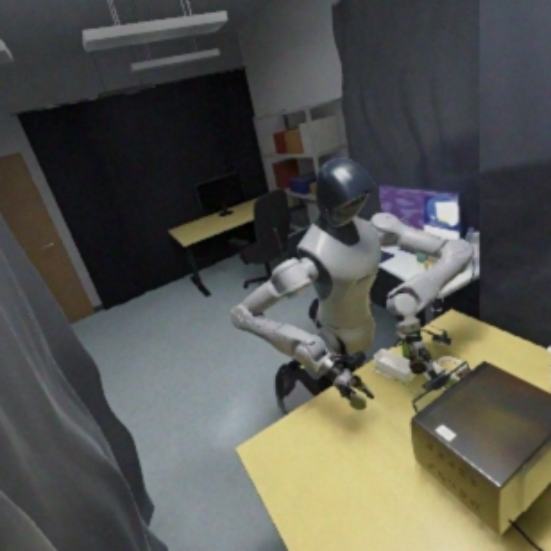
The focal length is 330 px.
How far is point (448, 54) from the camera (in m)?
1.71
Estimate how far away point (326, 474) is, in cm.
105.8
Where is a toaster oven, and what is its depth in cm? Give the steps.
Location: (503, 428)
Endpoints: (440, 484), (531, 384)
Size in pixels = √((531 - 440)² + (484 - 384)²) = 135 px
Actual size ≈ 38.6 cm
Depth = focal length · actual size / size in pixels = 330 · 38.6 / 135 = 94.4 cm
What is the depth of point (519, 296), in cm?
154.6
